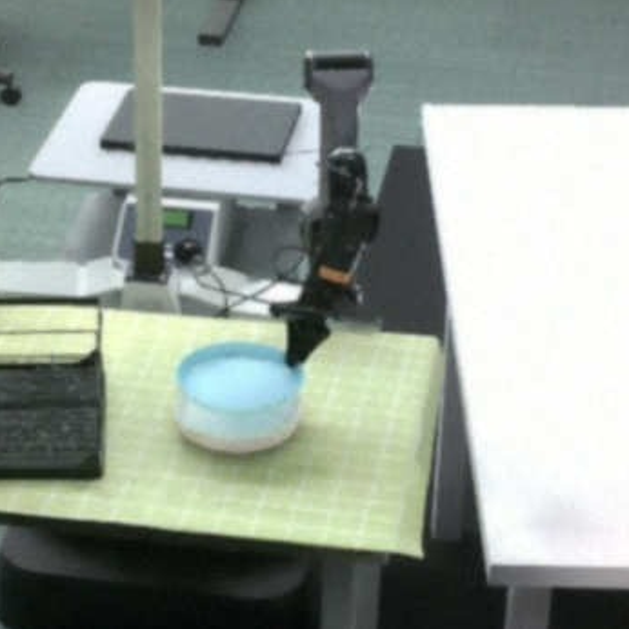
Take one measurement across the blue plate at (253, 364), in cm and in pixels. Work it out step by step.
Real size ~ 18.3 cm
Edges: (176, 379), (304, 379)
Apparent size = 304 - 176 = 128 px
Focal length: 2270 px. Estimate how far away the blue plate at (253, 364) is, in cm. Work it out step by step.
Depth = focal length * real size / apparent size = 2270 * 18.3 / 128 = 324.5 cm
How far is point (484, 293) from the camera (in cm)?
360.2
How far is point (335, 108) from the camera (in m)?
3.240
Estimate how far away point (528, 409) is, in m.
3.291
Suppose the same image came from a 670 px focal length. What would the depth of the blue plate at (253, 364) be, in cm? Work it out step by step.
Depth = focal length * real size / apparent size = 670 * 18.3 / 128 = 95.8 cm
